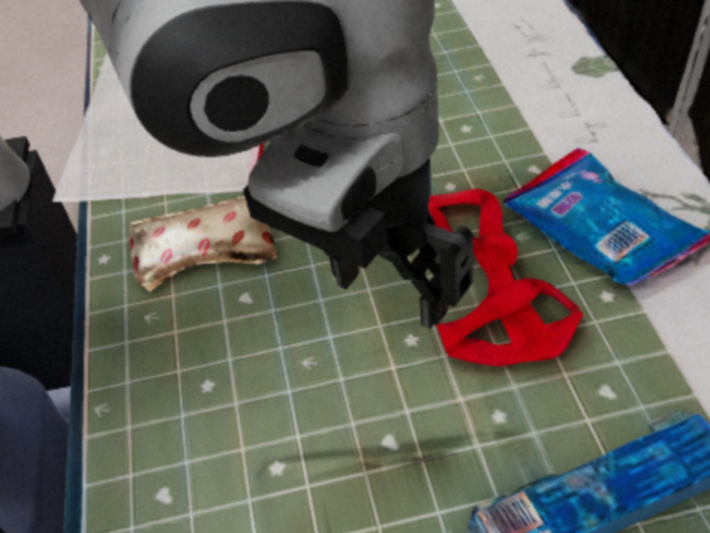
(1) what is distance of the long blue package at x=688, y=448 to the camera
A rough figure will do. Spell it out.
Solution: Sixty-three centimetres
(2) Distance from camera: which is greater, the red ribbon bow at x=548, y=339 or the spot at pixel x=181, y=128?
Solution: The red ribbon bow at x=548, y=339
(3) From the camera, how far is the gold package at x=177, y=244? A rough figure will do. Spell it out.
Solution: Eighty-four centimetres
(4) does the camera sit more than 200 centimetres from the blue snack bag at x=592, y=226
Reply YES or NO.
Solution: NO
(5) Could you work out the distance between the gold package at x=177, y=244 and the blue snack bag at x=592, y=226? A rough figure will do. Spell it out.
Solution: Forty-four centimetres
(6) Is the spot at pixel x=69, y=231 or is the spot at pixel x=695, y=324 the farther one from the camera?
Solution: The spot at pixel x=69, y=231
